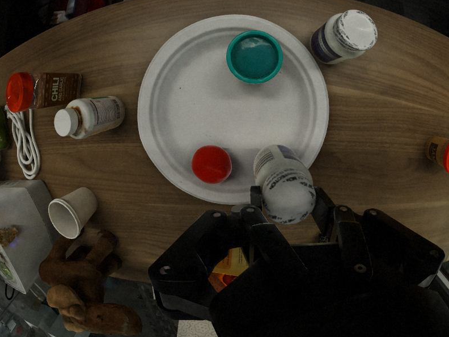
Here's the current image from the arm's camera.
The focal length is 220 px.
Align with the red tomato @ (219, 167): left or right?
The red tomato @ (219, 167)? left.

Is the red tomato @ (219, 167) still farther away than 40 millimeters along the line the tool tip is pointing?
Yep.

